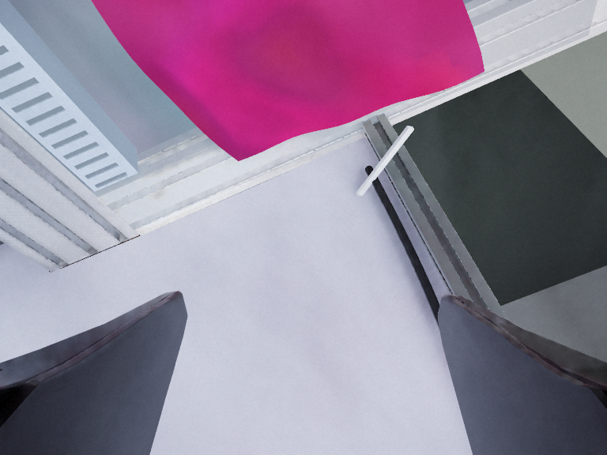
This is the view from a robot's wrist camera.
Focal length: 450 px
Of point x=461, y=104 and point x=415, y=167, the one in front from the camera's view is point x=415, y=167.
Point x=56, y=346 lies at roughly four inches from the camera.
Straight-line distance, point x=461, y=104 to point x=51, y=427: seventy-one inches.
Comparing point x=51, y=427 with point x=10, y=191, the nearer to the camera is point x=51, y=427.
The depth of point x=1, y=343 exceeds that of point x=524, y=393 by eleven inches.
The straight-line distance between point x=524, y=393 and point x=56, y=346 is four inches.
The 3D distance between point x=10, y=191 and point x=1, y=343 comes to five inches.
